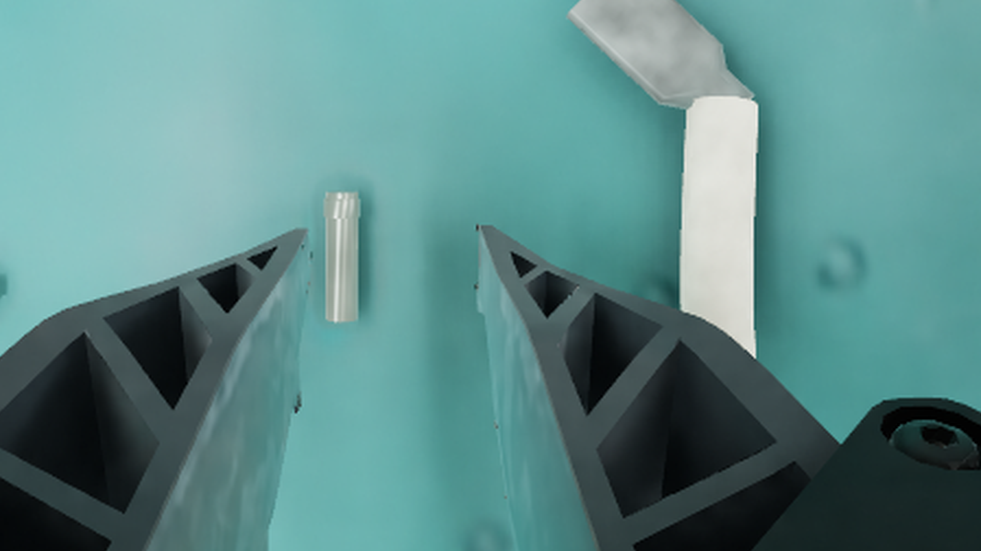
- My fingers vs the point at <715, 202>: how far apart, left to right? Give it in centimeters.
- Right: 4.1 centimeters.
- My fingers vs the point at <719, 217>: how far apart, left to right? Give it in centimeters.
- Right: 4.1 centimeters.
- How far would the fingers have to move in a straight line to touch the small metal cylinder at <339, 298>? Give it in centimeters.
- 2.5 centimeters.
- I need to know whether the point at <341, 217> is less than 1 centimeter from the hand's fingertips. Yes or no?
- No.
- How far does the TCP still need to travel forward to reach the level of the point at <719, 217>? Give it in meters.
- 0.011 meters.
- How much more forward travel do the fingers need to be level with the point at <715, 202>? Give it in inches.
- 0.5 inches.
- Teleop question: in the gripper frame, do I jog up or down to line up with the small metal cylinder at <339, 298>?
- Down.
